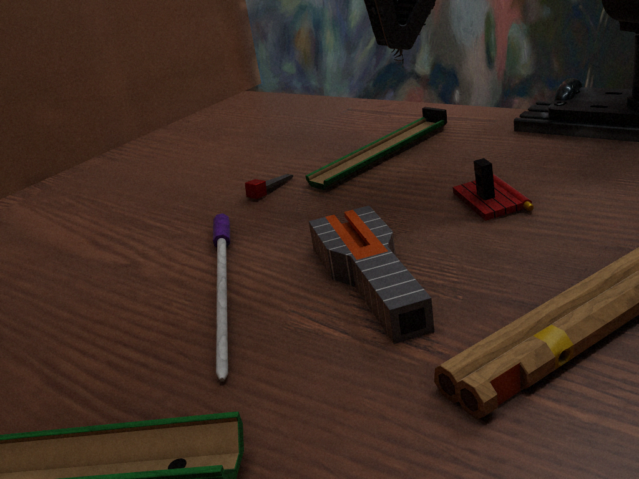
Looking at this photo, what's the depth of the long shallow trough seen at [351, 163]?
[A] 65.9 centimeters
[B] 12.1 centimeters
[C] 21.3 centimeters
[D] 37.5 centimeters
[A]
How far from the camera would you say the red-headed spike seen at [256, 192] is?
[A] 32.5 centimeters
[B] 120.0 centimeters
[C] 16.9 centimeters
[D] 62.5 centimeters
[D]
Does the surface at [133, 276] fall at a range of less than 30 centimeters from the camera?
[A] Yes
[B] No
[B]
Which has the lower depth value, the pole seen at [221, 292] or the wooden log wall seen at [510, 349]?
[A] the pole
[B] the wooden log wall
[B]
Judge whether the door seen at [478, 192] lies more than 40 centimeters away from the camera.
[A] No
[B] Yes
[B]
How far is the long shallow trough seen at [351, 163] to the surface at [379, 4]?
[A] 215.6 centimeters
[B] 104.1 centimeters
[C] 50.3 centimeters
[D] 24.3 centimeters
[D]
The surface at [612, 0] or the chimney seen at [357, 254], farther from camera?
[A] the chimney seen at [357, 254]
[B] the surface at [612, 0]
[B]
Work out how far the surface at [263, 410] is from the camera's viewpoint.
[A] 21.4 centimeters
[B] 37.4 centimeters
[B]
